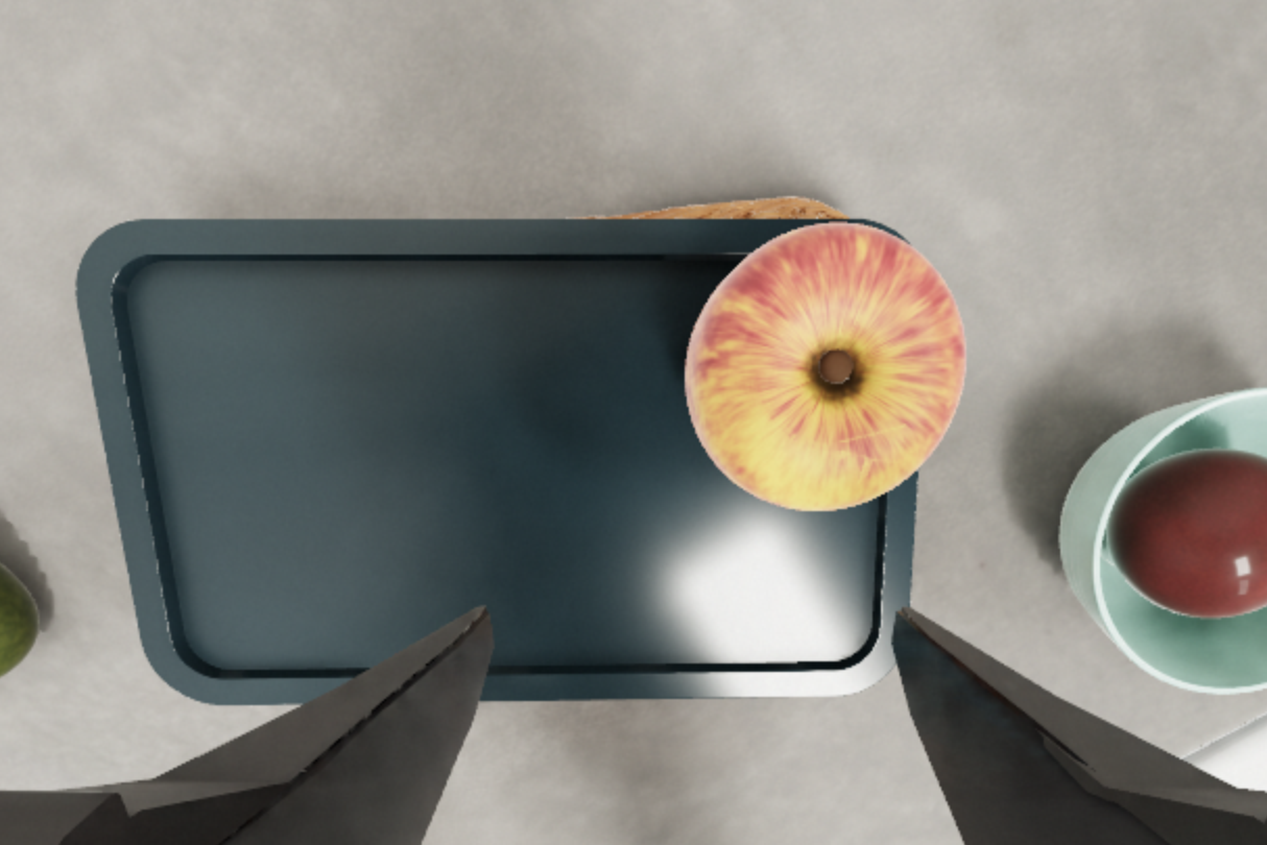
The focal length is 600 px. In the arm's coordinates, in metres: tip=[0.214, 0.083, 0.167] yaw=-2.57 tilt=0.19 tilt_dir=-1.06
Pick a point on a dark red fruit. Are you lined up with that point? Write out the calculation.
Dark red fruit: at (1220, 535)
Where the gripper would land: (688, 533)
Offset right in the picture ≈ 0.196 m
Offset up in the picture ≈ -0.001 m
Picture right, in the arm's axes = (cos(yaw), sin(yaw)) = (cos(-2.57), sin(-2.57)) = (-0.841, -0.541)
Picture up, in the arm's axes = (-sin(yaw), cos(yaw)) = (0.541, -0.841)
Move = offset right × picture right + offset up × picture up = 0.196 × (-0.841, -0.541) + (-0.001) × (0.541, -0.841) = (-0.165, -0.105) m
Target = tip + move = (0.214, 0.083) + (-0.165, -0.105) = (0.049, -0.022) m
Distance to move = √((-0.165)² + (-0.105)²) = 0.196 m
Lined up (within 0.02 m)? 0.196 ≥ 0.02, so no
